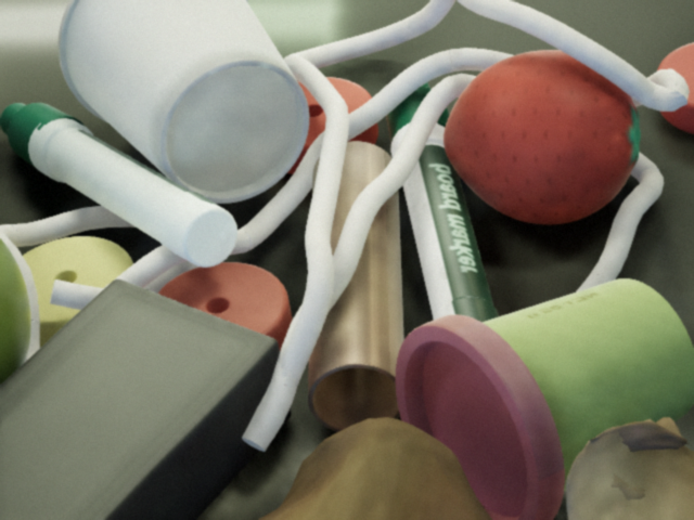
viewer distance to point <190, 86>: 488 mm.
larger camera distance the white rope at <322, 270> or point <655, 208>: Point <655, 208>.
the white marker at <102, 168> depth estimate: 508 mm.
